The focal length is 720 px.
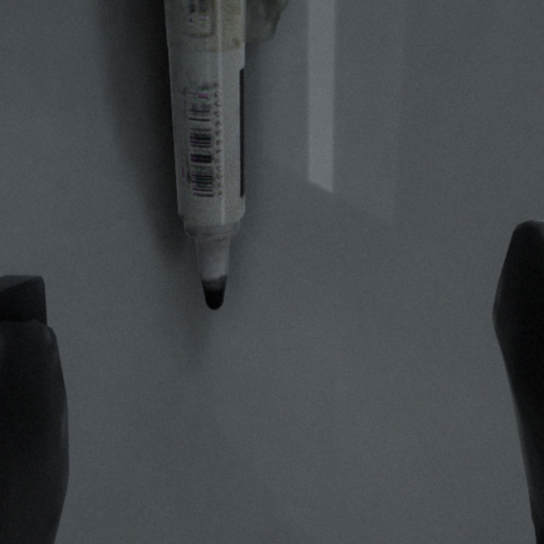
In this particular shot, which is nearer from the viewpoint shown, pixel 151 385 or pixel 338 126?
pixel 338 126

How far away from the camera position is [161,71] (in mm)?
157

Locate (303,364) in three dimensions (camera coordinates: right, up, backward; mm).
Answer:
(9, -25, -196)

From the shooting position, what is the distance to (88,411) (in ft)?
0.661

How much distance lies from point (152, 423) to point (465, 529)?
0.351 feet

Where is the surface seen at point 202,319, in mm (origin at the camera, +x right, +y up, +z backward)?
(-18, -13, -188)

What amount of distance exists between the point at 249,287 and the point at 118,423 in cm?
5.8

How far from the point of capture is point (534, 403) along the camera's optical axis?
0.238 ft

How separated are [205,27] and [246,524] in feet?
0.512

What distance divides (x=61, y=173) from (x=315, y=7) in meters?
0.069

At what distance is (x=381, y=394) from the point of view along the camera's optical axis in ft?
0.663

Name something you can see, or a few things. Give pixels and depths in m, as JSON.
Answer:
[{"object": "whiteboard marker", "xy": [206, 37], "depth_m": 0.131}]

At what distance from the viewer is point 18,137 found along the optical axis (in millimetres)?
163

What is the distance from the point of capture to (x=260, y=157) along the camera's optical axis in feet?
0.548

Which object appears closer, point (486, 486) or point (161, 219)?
point (161, 219)

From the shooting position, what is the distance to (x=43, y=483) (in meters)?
0.075

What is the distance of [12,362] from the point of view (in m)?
0.069

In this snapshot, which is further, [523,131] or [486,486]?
[486,486]
